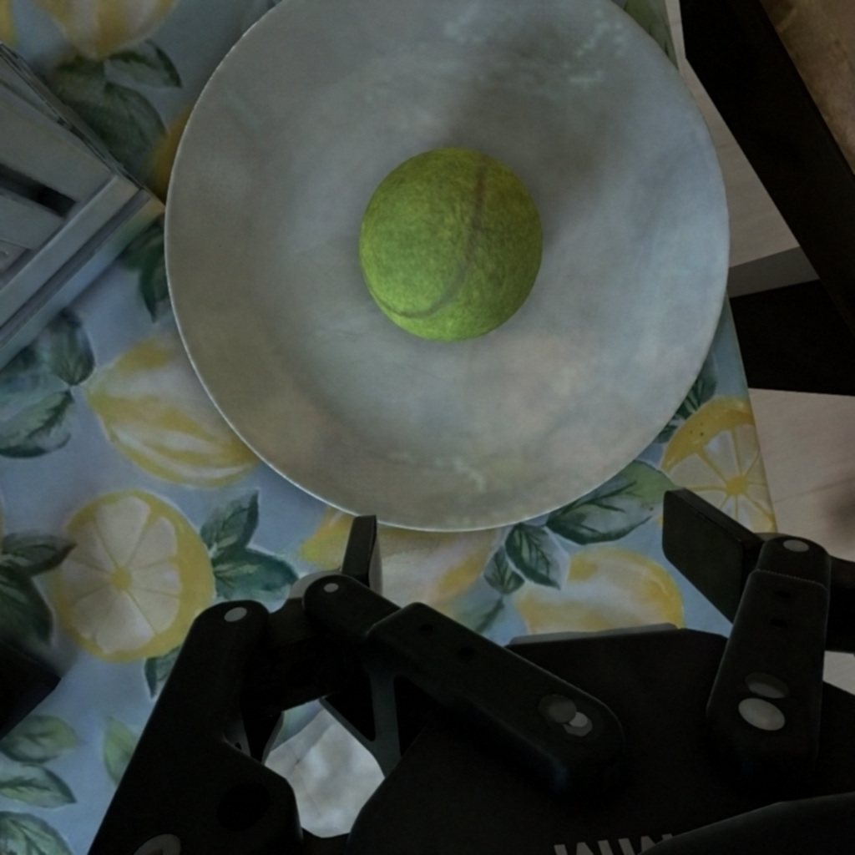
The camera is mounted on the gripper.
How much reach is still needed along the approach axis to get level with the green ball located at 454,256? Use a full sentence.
The along-axis distance from the fingertips to the green ball located at 454,256 works out to 1.3 cm.

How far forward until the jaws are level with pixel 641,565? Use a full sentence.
The gripper's remaining advance to be level with pixel 641,565 is 6.7 cm.

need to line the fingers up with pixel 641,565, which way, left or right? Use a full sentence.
The side of the gripper that pixel 641,565 is on is the right.

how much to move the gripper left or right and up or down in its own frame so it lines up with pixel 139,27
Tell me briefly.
You'd move 14.2 cm to the left and 17.5 cm up.

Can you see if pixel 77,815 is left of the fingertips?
Yes

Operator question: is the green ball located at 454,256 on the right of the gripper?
No

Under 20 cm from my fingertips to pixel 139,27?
No

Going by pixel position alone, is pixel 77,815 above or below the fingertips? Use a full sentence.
In the 2D image, pixel 77,815 is below the fingertips.

